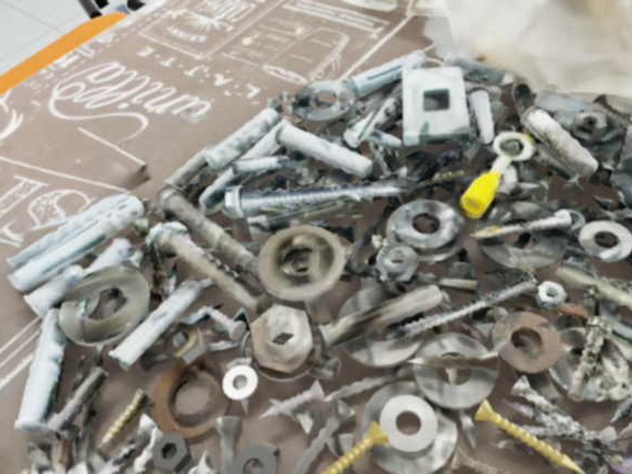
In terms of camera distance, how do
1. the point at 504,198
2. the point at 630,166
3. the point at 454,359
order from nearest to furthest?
the point at 454,359, the point at 630,166, the point at 504,198

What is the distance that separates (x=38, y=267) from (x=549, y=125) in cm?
17.3

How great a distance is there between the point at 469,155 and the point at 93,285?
13.0 cm

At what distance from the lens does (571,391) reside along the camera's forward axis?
0.132 m

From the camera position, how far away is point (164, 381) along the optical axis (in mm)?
158

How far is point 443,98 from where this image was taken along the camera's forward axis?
0.616 feet

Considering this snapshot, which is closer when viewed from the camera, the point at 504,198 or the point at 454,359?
the point at 454,359

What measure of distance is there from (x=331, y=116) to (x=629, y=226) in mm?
105

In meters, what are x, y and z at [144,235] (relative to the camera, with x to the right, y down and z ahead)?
(-0.060, -0.001, 0.184)

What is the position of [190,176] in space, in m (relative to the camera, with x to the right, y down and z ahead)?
(-0.047, -0.023, 0.200)

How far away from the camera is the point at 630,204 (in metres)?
0.151

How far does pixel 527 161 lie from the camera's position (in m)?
0.192

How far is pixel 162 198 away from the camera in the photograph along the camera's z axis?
0.186 m

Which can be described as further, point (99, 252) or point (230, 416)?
point (99, 252)

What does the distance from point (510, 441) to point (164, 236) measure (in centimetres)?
11.8

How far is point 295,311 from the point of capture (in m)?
0.147

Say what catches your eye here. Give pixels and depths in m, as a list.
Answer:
- slim whitish cylinder (122, 353): 0.152 m
- washer (628, 190): 0.154 m

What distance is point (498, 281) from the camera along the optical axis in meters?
0.154
